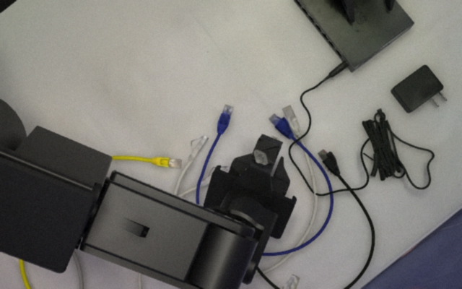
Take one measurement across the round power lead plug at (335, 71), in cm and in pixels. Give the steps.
Actual size: about 3.7 cm
Edge pixels: (324, 80), (347, 62)
Apparent size = sqrt((347 - 324)^2 + (80 - 62)^2) = 29 px
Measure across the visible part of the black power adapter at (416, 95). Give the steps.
Actual size: about 5.6 cm
Edge pixels: (402, 106), (438, 80)
Apparent size = sqrt((438 - 402)^2 + (106 - 80)^2) = 44 px
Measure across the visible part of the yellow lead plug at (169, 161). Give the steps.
Actual size: about 4.0 cm
Edge pixels: (151, 160), (181, 163)
Apparent size = sqrt((181 - 151)^2 + (163 - 160)^2) = 30 px
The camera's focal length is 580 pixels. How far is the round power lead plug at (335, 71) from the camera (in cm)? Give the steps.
Depth = focal length * actual size / apparent size = 580 * 3.7 / 29 = 74.0 cm
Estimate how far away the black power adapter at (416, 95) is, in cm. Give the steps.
Depth = focal length * actual size / apparent size = 580 * 5.6 / 44 = 73.8 cm
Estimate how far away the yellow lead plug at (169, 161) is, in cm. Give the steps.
Depth = focal length * actual size / apparent size = 580 * 4.0 / 30 = 77.3 cm
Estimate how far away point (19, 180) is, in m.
0.46
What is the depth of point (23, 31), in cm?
81.6
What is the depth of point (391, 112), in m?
0.77
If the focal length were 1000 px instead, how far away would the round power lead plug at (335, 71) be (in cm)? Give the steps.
Depth = focal length * actual size / apparent size = 1000 * 3.7 / 29 = 127.6 cm
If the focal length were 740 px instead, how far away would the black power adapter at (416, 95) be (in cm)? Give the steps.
Depth = focal length * actual size / apparent size = 740 * 5.6 / 44 = 94.2 cm
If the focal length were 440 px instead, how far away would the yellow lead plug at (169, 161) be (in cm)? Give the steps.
Depth = focal length * actual size / apparent size = 440 * 4.0 / 30 = 58.7 cm
